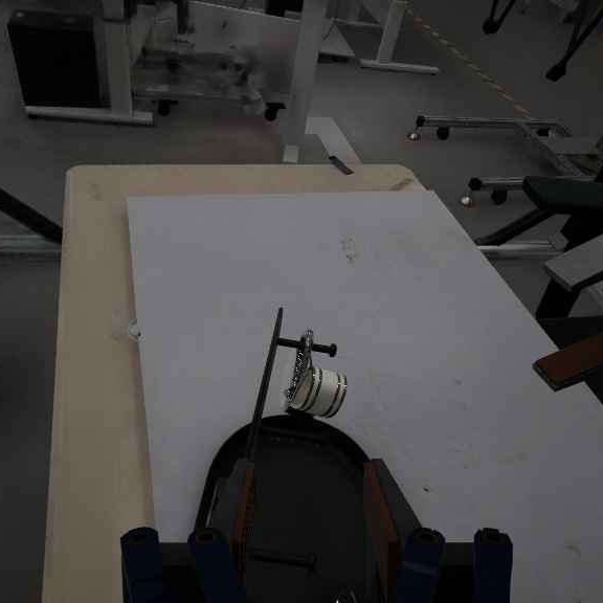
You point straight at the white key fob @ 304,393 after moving 0.1 cm to the left and 1.4 cm up.
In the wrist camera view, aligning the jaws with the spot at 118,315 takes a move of 21.3 cm to the left and 1.0 cm up.
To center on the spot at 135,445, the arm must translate left.
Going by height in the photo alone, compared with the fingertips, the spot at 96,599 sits lower.
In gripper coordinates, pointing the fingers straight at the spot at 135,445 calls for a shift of 15.9 cm to the left and 9.7 cm down.
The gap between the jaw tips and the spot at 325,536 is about 25.5 cm.
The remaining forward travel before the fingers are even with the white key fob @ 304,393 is 7.6 cm.
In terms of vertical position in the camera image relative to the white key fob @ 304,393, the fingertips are further down.
